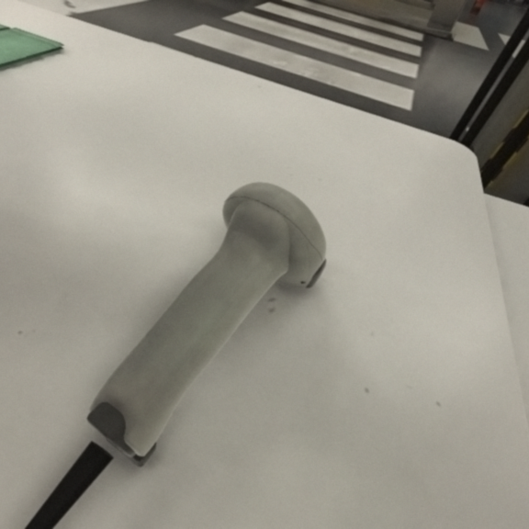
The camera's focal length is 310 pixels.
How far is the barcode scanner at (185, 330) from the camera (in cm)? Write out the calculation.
Real size: about 12.5 cm
Endpoints: (94, 427), (305, 204)
Size in pixels = sqrt((305 - 94)^2 + (427 - 204)^2) = 307 px
Distance from the camera = focal length * real size / size in pixels = 310 * 12.5 / 307 = 12.6 cm
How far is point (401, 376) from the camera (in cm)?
19.3
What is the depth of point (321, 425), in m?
0.167
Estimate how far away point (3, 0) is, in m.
0.522
